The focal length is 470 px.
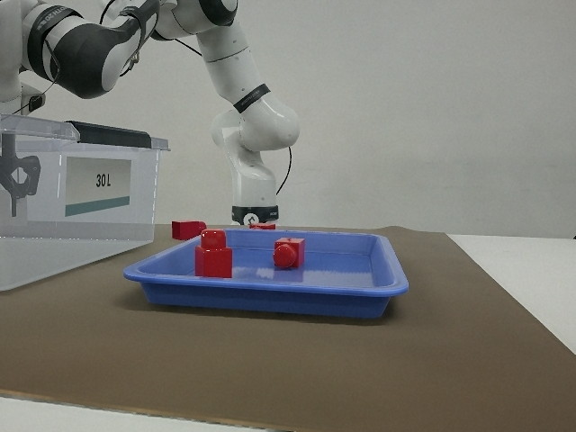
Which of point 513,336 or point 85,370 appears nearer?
point 85,370

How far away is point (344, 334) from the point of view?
37.4 cm

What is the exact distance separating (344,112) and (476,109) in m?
0.423

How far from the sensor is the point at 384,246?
1.992 feet

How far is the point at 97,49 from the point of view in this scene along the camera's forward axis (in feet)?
2.017

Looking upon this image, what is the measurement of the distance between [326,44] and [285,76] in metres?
0.170

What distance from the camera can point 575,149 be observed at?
1470 millimetres

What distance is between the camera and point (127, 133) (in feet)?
2.037

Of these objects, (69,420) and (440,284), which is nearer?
(69,420)

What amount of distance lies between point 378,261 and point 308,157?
3.568 ft

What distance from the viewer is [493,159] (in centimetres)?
151.9

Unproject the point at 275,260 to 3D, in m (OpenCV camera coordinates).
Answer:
(-0.015, 0.055, 0.578)

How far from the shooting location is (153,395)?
269 millimetres

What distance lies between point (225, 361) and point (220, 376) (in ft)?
0.076

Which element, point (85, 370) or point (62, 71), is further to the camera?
point (62, 71)

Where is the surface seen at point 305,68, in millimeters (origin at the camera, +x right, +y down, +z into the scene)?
(60, -502, 1607)

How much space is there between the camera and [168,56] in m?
1.696
